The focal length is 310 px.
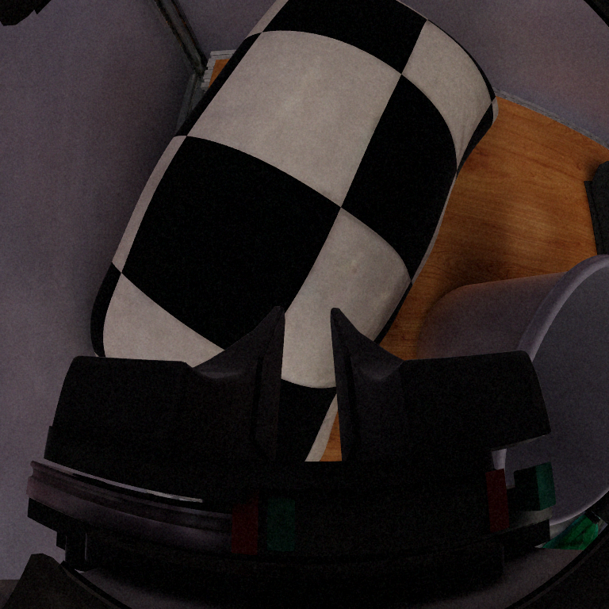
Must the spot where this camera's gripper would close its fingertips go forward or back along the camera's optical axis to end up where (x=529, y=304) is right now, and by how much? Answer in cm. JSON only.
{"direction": "forward", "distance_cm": 5.6}

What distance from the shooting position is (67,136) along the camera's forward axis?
0.230 metres

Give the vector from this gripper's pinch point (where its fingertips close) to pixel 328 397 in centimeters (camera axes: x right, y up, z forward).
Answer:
(2.6, -10.5, 19.4)

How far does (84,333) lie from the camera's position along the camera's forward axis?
319 millimetres

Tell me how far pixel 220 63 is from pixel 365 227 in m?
0.437

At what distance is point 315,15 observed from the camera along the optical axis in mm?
218

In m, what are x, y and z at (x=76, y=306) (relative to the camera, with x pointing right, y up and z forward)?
(-0.269, -0.002, 0.301)

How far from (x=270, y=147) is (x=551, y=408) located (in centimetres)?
45.9

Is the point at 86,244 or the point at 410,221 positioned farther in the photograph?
the point at 86,244

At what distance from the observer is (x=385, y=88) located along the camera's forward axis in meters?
0.222

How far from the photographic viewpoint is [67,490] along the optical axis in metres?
0.031

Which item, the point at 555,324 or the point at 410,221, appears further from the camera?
the point at 555,324

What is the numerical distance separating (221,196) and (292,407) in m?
0.206

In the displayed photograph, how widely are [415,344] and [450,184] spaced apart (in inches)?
9.09

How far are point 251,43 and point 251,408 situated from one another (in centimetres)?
33.7

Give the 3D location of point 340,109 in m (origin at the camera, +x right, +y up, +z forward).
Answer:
(0.029, 0.158, 0.218)

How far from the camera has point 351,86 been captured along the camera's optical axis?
0.711 ft

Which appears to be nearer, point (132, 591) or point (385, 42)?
point (132, 591)

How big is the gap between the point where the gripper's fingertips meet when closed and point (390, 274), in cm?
15.5

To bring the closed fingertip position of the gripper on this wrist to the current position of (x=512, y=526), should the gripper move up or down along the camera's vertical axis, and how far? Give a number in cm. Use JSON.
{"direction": "down", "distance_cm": 3.0}

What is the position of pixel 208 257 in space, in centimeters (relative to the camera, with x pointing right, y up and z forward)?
(-7.6, 3.7, 23.6)

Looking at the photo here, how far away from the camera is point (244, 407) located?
70 mm

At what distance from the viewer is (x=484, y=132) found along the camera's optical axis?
0.352m

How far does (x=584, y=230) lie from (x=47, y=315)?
0.835 metres

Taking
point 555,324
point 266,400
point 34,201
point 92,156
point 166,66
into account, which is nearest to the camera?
point 266,400

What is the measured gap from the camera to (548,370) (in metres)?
0.352

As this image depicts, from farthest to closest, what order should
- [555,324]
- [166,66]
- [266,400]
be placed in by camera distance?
[166,66], [555,324], [266,400]
